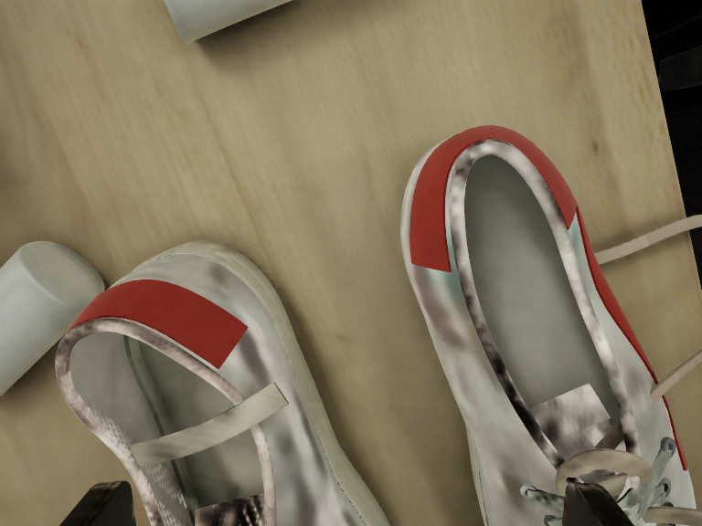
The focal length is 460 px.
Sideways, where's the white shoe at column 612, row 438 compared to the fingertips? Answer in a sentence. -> My estimate is 7.9 centimeters to the right.
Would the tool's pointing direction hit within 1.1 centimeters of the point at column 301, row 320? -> No
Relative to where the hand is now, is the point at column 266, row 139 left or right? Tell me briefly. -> Going by the photo, left.
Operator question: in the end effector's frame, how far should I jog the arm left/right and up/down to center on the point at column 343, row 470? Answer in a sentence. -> It's 0.2 centimeters to the left and 5.6 centimeters down.
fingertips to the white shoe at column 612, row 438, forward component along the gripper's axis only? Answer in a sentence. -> The white shoe at column 612, row 438 is 3.1 centimeters ahead.
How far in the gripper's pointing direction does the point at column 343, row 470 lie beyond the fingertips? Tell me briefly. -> Around 8.4 centimeters to go.
